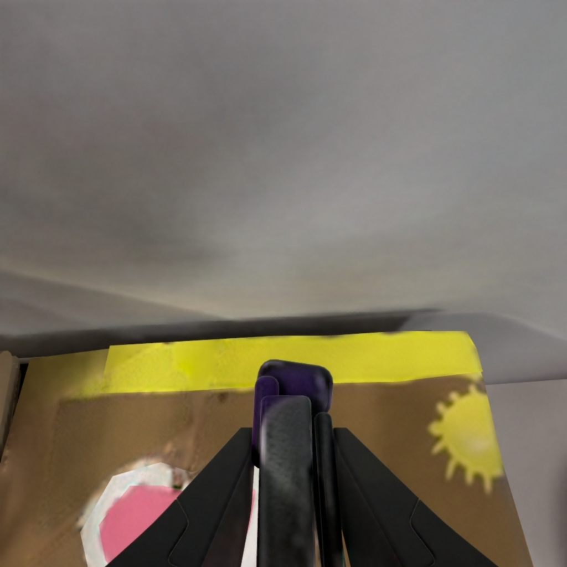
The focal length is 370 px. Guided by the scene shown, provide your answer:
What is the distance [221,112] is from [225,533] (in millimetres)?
86

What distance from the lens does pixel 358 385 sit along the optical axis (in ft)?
0.642

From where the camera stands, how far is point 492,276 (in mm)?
180

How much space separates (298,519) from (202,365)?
12.3cm

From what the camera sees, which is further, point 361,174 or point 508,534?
point 508,534

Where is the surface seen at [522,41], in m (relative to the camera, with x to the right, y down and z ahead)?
(0.045, -0.046, 0.071)

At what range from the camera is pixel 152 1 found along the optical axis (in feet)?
0.197

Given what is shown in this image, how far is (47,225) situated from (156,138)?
0.054m

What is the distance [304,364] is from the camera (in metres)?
0.112

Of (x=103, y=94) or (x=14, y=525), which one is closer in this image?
(x=103, y=94)

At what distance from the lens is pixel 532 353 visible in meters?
0.386

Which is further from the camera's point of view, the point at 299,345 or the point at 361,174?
the point at 299,345

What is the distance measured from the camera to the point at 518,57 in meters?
0.074

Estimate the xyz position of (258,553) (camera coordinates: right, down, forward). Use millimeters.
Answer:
(-6, 61, 84)

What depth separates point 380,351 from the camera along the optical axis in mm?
202

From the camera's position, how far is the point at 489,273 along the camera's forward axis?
0.580 feet

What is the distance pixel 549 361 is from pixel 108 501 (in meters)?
0.480
